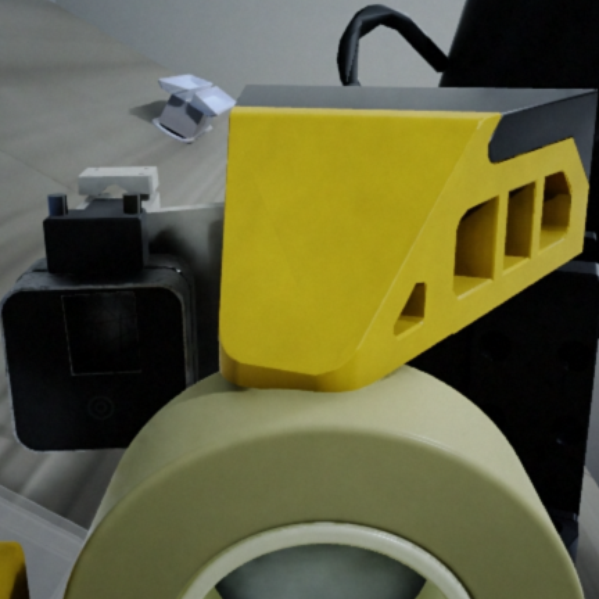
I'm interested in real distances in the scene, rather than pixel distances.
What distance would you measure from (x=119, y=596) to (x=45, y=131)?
799mm

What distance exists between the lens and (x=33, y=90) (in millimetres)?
922

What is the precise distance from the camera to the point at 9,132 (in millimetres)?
729

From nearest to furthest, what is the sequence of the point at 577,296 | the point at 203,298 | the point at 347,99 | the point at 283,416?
the point at 283,416 < the point at 347,99 < the point at 577,296 < the point at 203,298

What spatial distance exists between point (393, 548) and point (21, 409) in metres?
0.120

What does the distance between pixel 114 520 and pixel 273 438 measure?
0.059 feet

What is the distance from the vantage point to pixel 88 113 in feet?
3.184

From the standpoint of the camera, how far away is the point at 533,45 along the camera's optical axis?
192mm

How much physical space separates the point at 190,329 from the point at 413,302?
10.0 centimetres

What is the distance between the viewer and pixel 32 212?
1.929 ft

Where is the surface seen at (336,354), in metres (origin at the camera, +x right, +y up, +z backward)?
(0.004, -0.006, -0.075)

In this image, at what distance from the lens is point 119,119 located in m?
1.034

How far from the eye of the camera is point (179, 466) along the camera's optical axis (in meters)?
0.070

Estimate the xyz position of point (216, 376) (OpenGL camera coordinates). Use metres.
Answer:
(-0.009, -0.009, -0.085)

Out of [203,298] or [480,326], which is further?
[203,298]

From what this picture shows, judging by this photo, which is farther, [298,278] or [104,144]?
[104,144]

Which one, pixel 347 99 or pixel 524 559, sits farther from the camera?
pixel 347 99

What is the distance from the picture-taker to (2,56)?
99.3 centimetres

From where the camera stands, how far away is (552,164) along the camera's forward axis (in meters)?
0.101

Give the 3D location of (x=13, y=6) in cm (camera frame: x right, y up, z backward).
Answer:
(-56.2, 57.5, -139.5)

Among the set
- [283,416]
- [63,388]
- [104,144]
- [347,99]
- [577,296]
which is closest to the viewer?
[283,416]

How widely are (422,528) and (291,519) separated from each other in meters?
0.013

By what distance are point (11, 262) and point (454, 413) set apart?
471 mm
